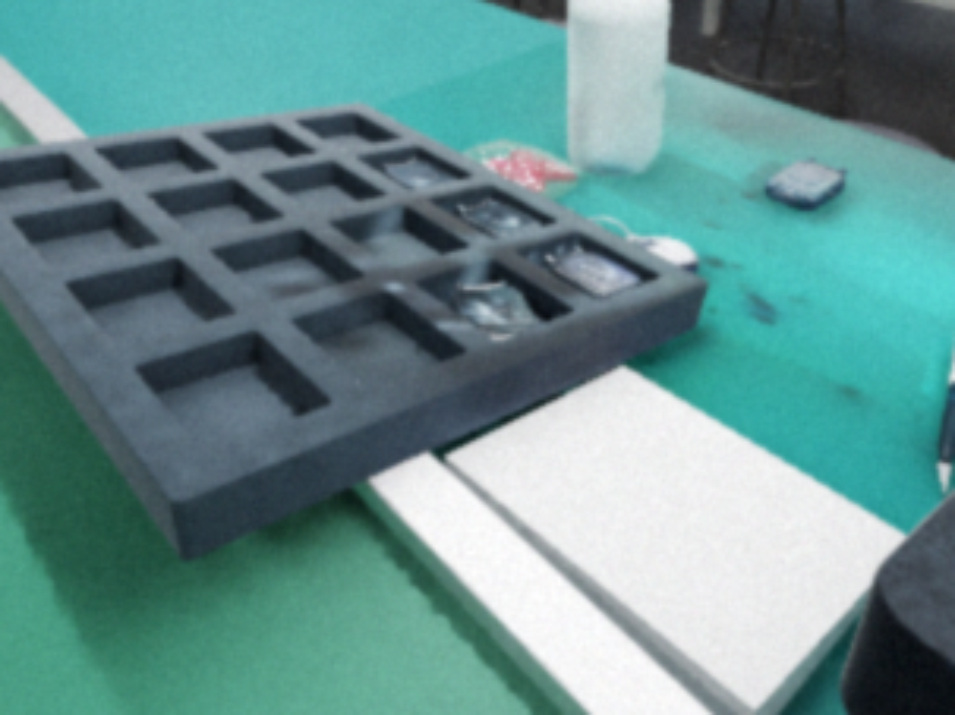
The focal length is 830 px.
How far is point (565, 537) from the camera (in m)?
0.326
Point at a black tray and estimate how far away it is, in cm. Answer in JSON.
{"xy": [291, 360], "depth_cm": 35.4}
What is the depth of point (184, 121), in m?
0.732
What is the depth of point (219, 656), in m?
0.308
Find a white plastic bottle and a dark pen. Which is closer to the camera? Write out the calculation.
White plastic bottle: pixel (628, 77), depth ~ 57.5 cm
Dark pen: pixel (950, 420), depth ~ 40.1 cm
Depths: 40.1 < 57.5
Answer: dark pen
